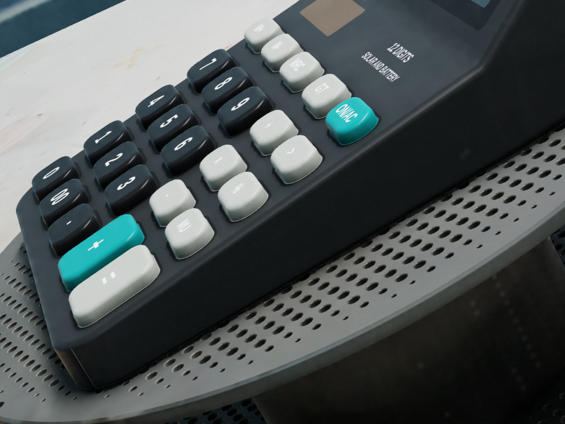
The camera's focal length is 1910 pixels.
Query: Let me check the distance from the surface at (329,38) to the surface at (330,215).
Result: about 8.0 cm
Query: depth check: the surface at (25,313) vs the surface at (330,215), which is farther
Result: the surface at (25,313)
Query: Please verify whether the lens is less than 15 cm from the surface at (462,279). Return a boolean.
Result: false
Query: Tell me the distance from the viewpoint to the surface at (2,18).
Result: about 109.0 cm
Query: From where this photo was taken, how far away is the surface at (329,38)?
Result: about 45.6 cm
